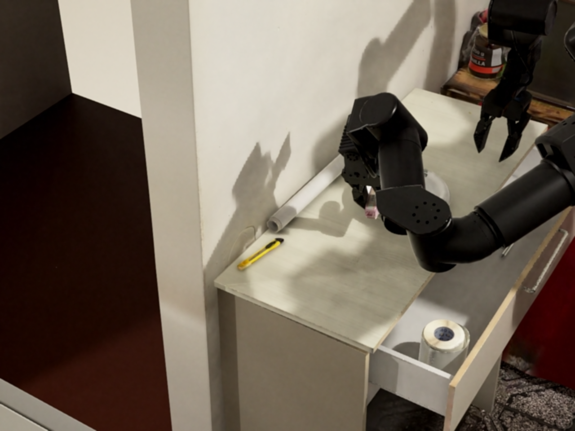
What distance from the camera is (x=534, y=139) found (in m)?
2.382

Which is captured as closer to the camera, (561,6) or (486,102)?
(486,102)

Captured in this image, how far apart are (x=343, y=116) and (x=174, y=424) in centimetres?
84.4

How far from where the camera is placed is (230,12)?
1.695 m

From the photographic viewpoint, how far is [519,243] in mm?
2290

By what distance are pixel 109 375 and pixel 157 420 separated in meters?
0.262

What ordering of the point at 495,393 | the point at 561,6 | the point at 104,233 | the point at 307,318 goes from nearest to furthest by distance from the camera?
the point at 307,318
the point at 561,6
the point at 495,393
the point at 104,233

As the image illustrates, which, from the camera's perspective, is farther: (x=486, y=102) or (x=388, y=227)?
(x=486, y=102)

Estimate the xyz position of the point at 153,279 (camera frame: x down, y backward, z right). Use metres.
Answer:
(0.238, -3.577, -0.495)

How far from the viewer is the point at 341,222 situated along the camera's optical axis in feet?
6.989

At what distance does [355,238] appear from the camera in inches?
82.11

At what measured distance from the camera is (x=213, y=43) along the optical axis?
5.520 ft

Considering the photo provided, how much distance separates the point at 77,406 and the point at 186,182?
1.526 meters

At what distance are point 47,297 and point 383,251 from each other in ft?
5.964

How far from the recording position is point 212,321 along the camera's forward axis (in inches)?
80.57

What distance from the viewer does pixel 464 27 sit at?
2775 mm

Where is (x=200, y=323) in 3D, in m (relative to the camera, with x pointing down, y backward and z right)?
(0.227, -2.036, -0.183)
